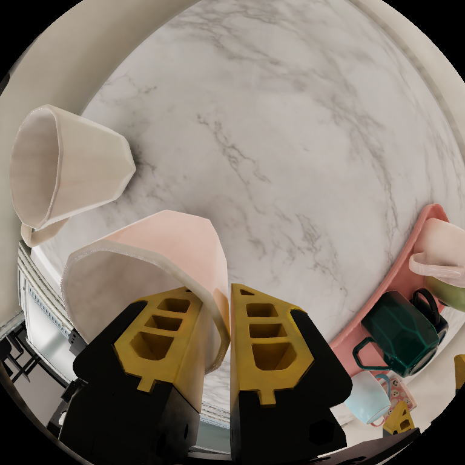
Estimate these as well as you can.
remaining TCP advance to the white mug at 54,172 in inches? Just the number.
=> 2.3
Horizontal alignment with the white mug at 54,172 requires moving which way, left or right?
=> left
